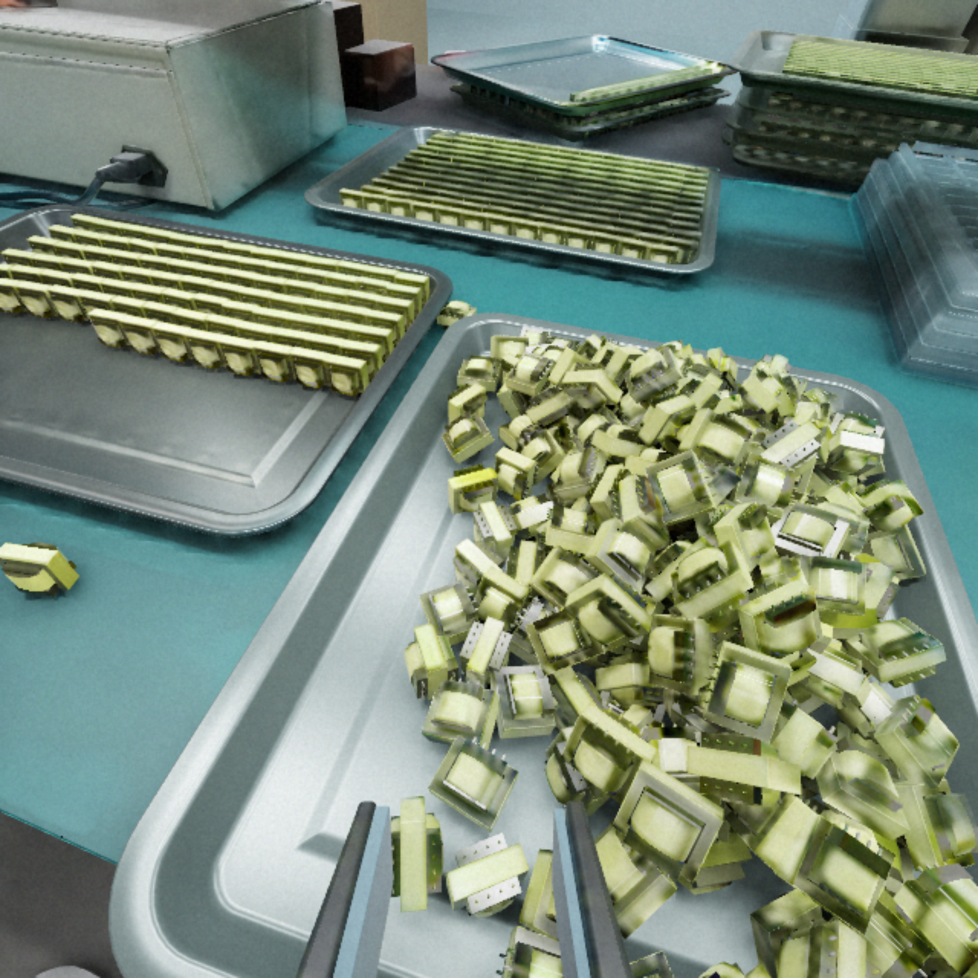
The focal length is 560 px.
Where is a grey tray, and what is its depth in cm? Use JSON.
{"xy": [501, 87], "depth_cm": 77.5}
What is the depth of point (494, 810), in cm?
19.1
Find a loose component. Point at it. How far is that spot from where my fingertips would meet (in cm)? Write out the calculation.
Where the fingertips would meet: pixel (471, 842), depth ≈ 12.9 cm
Loose component: pixel (477, 882), depth ≈ 17.5 cm
Forward = object depth - fingertip depth = 17.5 - 12.9 = 4.6 cm
Right of the fingertips ≈ 0.0 cm
Down from the fingertips ≈ 4.1 cm
Straight-line distance = sqrt(forward^2 + right^2 + down^2) = sqrt(4.6^2 + 0.0^2 + 4.1^2) = 6.2 cm
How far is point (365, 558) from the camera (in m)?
0.28
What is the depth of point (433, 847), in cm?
17.3
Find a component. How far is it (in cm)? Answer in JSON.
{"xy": [202, 346], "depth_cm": 36.6}
